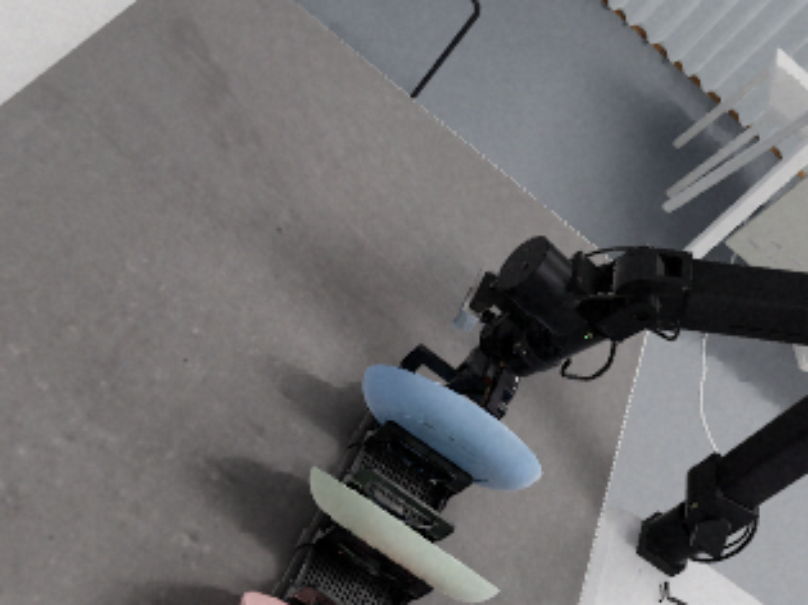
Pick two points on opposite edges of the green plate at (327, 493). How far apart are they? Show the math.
Actual span: about 17.4 cm
Opposite edges: (310, 484), (483, 599)
Apparent span = sqrt((483 - 310)^2 + (599 - 484)^2) = 208 px
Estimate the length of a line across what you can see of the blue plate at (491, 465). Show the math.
Actual span: about 18.8 cm
Opposite edges: (366, 372), (533, 483)
Apparent span = sqrt((533 - 366)^2 + (483 - 372)^2) = 201 px
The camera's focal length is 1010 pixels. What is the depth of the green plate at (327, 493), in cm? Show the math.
Distance = focal length * actual span / apparent span = 1010 * 17.4 / 208 = 84.5 cm
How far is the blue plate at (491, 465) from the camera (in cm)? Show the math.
Distance = focal length * actual span / apparent span = 1010 * 18.8 / 201 = 94.5 cm
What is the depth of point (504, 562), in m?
1.060
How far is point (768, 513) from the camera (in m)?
2.702
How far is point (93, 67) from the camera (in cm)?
107.1
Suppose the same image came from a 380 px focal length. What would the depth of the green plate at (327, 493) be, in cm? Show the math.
Distance = focal length * actual span / apparent span = 380 * 17.4 / 208 = 31.8 cm
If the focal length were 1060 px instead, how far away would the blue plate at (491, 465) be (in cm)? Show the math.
Distance = focal length * actual span / apparent span = 1060 * 18.8 / 201 = 99.1 cm
